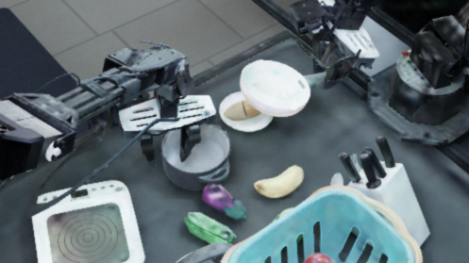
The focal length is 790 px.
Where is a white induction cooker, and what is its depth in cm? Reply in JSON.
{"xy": [74, 234], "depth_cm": 120.8}
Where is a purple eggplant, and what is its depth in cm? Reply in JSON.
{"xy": [215, 201], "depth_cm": 127.5}
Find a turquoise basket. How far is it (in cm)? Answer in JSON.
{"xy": [402, 249], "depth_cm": 111.8}
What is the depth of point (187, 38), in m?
2.76
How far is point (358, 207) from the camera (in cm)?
117.0
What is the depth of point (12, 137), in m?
0.85
